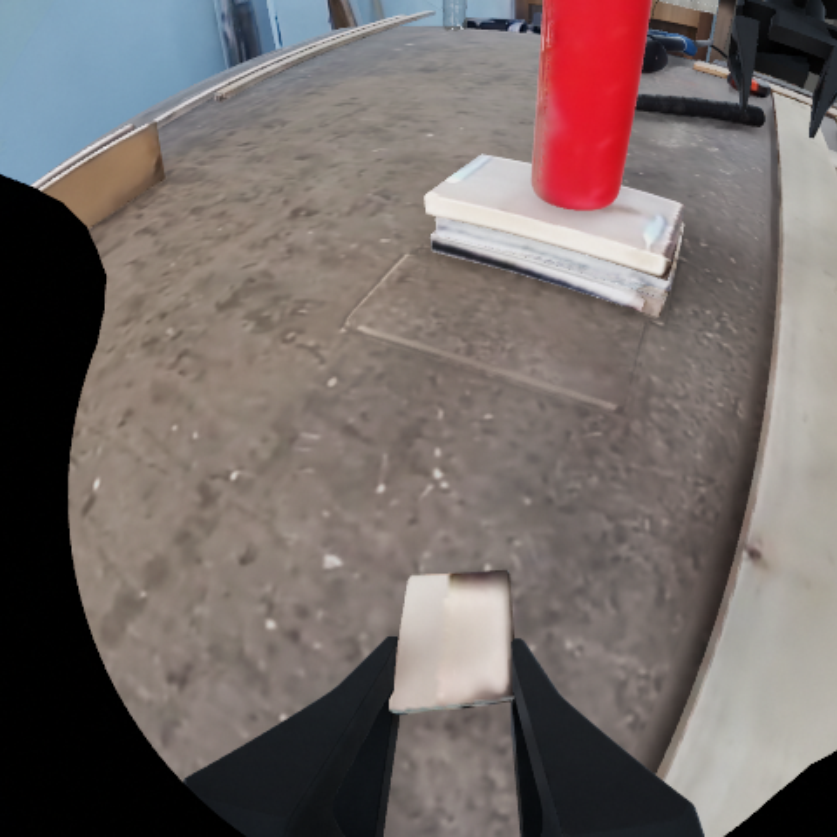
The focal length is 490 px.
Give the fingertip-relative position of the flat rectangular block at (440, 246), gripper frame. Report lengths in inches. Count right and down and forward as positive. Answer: (-0.9, -4.4, +9.3)
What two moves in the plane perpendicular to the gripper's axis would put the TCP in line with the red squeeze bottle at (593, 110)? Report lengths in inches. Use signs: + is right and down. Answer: (+2.5, -7.3)
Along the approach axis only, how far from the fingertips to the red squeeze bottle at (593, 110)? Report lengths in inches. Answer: 6.2
